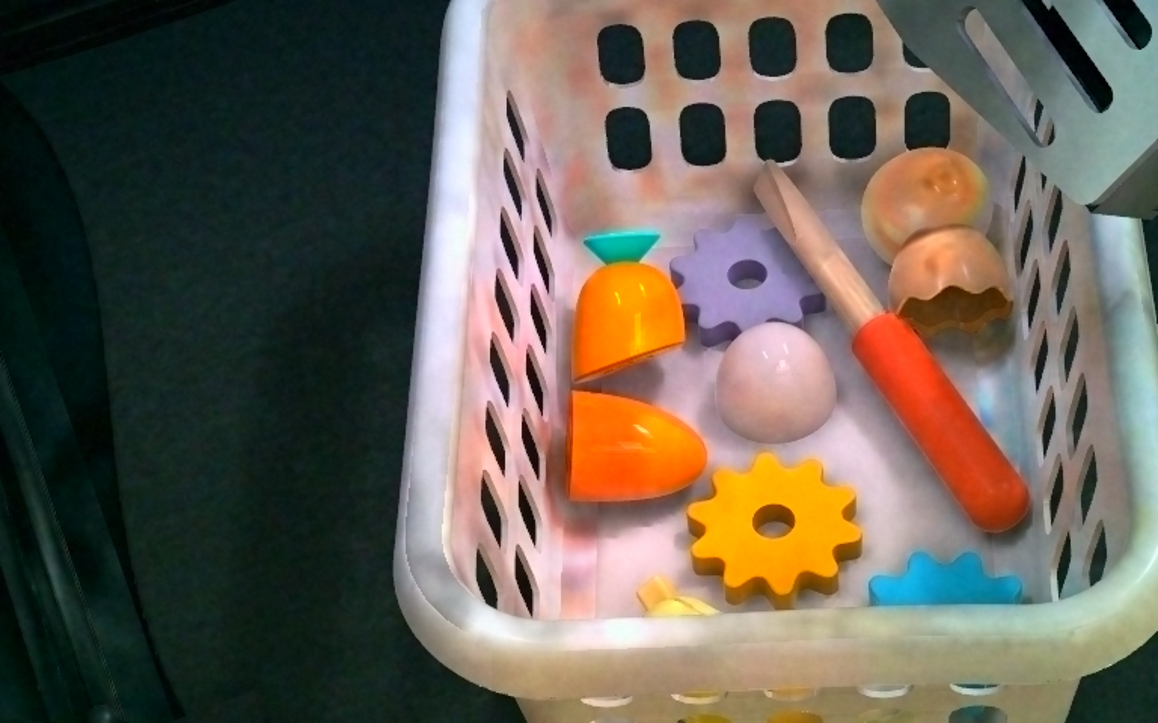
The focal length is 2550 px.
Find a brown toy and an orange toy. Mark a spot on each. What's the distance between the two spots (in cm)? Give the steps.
Brown toy: at (900, 204), depth: about 80.5 cm
Orange toy: at (670, 454), depth: about 76.8 cm
Offset across the image: about 10.7 cm
Depth offset = 80.5 - 76.8 = 3.7 cm
Total distance = sqrt(offset across the image^2 + depth offset^2) = sqrt(10.7^2 + 3.7^2) = 11.3 cm
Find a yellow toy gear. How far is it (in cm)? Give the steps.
Location: (766, 502)
Edge pixels: (698, 539), (851, 522)
Size in the image = sqrt((851 - 698)^2 + (539 - 522)^2) = 154 px
Real size: about 4.6 cm
Depth = focal length * real size / size in the image = 2550 * 4.6 / 154 = 76.2 cm
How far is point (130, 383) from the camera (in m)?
0.85
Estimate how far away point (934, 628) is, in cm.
61.6
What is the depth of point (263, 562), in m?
0.79
